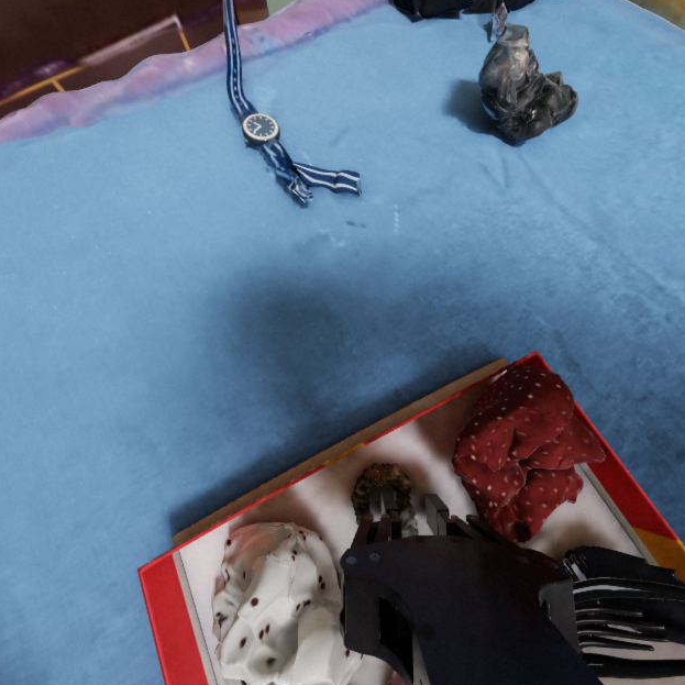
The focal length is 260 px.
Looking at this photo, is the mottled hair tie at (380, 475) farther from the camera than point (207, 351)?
nope
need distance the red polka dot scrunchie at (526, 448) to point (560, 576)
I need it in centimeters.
4.9 cm
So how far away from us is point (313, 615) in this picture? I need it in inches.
4.9 in
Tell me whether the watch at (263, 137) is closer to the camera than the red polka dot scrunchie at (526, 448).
nope
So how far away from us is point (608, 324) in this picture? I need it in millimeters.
221 mm
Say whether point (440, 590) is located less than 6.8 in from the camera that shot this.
yep
